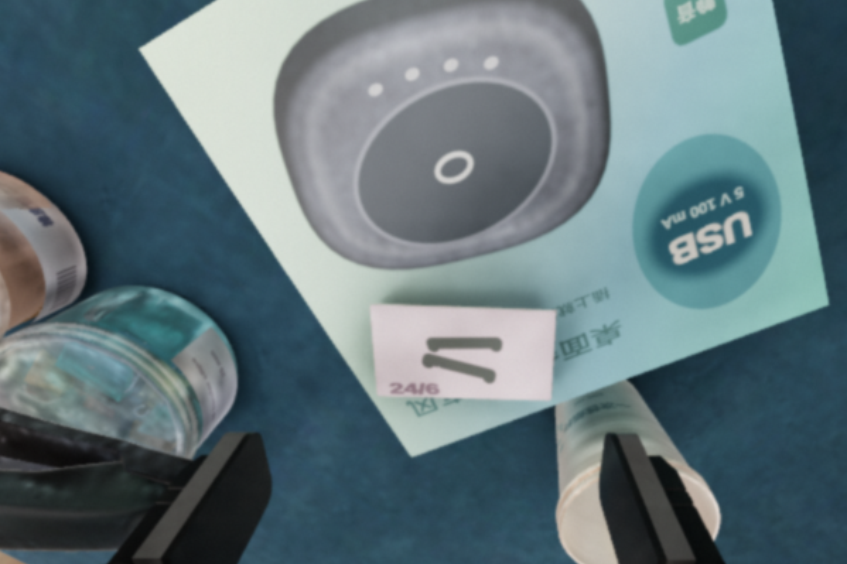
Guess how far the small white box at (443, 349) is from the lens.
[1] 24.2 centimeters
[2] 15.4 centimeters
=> 2
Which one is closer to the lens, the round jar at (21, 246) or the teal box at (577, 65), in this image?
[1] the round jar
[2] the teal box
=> 2
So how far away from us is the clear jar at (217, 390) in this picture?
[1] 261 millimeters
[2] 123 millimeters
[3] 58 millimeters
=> 1
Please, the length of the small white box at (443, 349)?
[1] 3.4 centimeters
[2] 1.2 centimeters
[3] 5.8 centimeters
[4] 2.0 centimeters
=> 3
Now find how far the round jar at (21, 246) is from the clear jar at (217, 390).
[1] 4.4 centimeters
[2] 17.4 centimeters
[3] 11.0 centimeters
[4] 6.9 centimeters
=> 3
